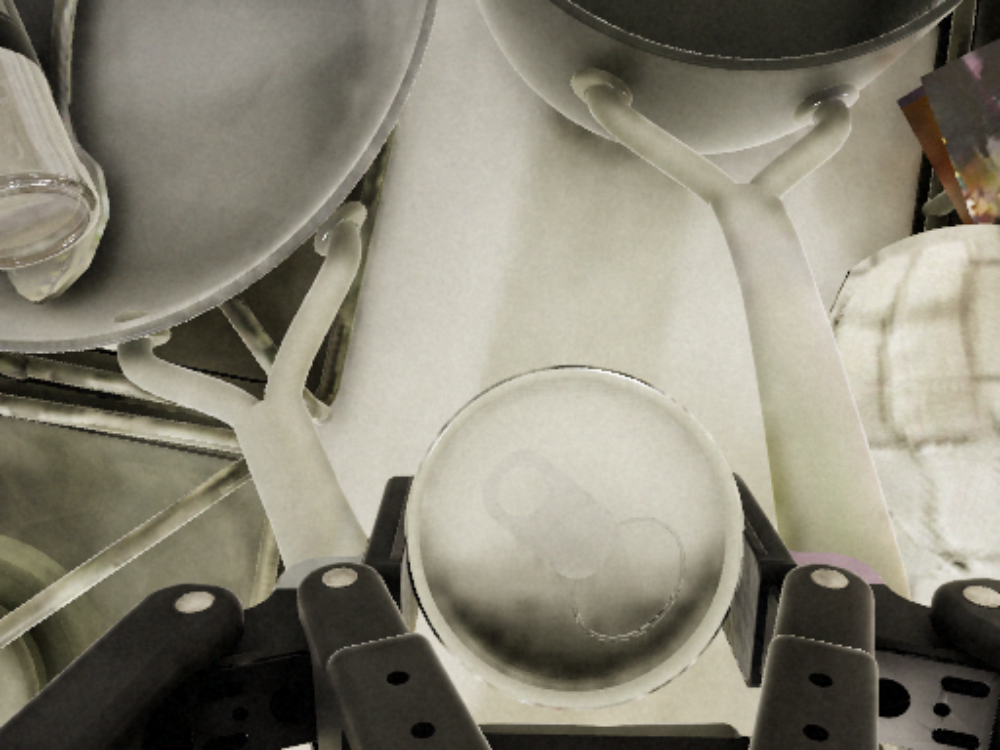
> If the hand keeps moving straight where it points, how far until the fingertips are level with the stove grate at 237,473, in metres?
0.079 metres
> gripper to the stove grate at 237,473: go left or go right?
Left
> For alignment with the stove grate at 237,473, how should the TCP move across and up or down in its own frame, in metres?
Left: 0.088 metres, down: 0.026 metres
